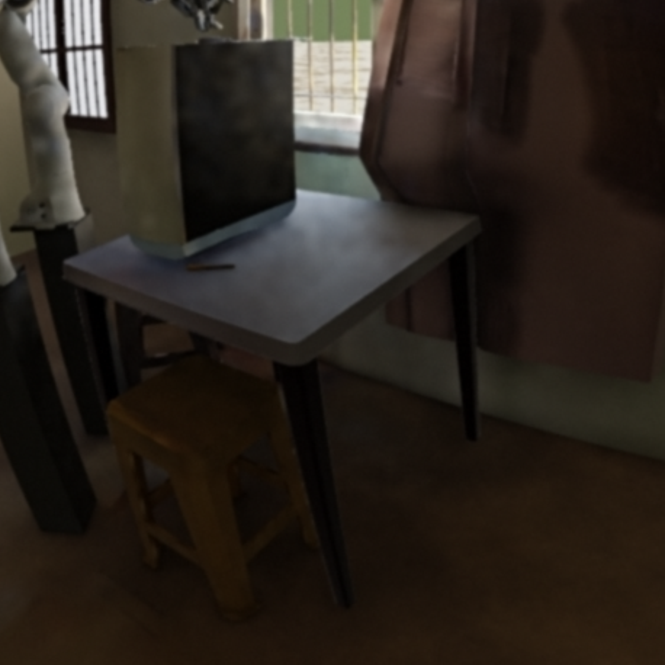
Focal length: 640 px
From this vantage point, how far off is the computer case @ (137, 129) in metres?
1.29 m
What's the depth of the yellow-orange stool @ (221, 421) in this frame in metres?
1.31 m
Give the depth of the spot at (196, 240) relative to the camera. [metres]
1.41 m
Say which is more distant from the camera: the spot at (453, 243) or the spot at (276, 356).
The spot at (453, 243)
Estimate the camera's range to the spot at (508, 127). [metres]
1.38 m
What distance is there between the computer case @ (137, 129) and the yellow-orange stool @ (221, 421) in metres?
0.62 m
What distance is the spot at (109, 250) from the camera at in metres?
1.55 m
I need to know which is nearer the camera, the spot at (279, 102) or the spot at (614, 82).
The spot at (614, 82)
